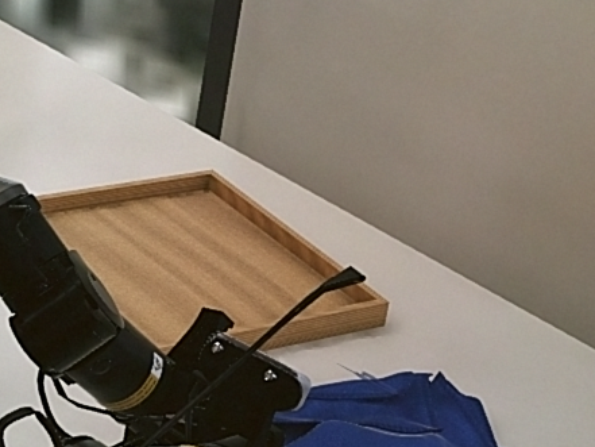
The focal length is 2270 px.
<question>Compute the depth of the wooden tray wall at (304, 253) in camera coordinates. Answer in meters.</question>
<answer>approx. 2.2 metres</answer>
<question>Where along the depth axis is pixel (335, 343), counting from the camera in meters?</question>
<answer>approx. 2.0 metres</answer>
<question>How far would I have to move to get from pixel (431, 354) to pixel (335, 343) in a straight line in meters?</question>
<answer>approx. 0.1 metres</answer>
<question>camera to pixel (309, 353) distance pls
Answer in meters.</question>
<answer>approx. 2.0 metres</answer>
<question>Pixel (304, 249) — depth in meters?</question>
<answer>approx. 2.1 metres</answer>
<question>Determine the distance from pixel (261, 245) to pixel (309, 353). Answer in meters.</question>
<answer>approx. 0.2 metres</answer>
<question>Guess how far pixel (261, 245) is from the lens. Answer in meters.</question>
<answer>approx. 2.2 metres</answer>
